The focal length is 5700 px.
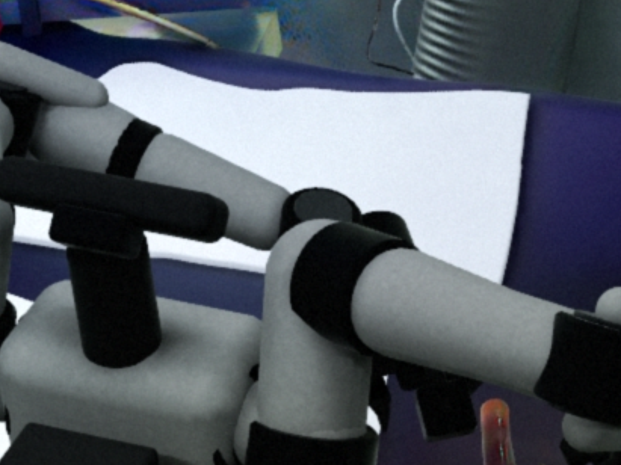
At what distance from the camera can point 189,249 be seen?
16.830ft

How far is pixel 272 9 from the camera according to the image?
5.500 m

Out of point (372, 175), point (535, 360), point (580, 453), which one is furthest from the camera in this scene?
point (372, 175)

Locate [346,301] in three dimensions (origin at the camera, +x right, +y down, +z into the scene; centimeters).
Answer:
(2.6, 4.9, 408.3)

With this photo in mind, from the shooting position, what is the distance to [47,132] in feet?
14.690

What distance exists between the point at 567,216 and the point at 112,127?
2.499ft

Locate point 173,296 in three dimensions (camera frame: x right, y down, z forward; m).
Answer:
(-0.123, 0.057, 5.090)

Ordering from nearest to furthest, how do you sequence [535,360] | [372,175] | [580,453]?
[535,360], [580,453], [372,175]

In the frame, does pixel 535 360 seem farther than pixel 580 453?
No

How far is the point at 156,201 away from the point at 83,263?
76mm

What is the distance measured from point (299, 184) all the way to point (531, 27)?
0.310 meters

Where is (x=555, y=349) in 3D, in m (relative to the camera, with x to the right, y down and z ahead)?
(0.171, 0.082, 3.978)

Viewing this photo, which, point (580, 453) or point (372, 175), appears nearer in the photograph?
point (580, 453)

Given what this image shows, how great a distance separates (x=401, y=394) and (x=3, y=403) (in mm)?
752

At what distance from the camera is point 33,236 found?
517.1 cm

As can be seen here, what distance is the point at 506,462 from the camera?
468.0 cm

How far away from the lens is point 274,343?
4.143 metres

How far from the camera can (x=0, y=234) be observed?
4.216 m

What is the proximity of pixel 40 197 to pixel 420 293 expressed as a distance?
300 mm

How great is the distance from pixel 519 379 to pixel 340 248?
0.184 metres

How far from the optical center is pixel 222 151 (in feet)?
17.198

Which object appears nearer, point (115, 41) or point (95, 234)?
point (95, 234)

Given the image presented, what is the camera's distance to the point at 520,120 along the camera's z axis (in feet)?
17.148
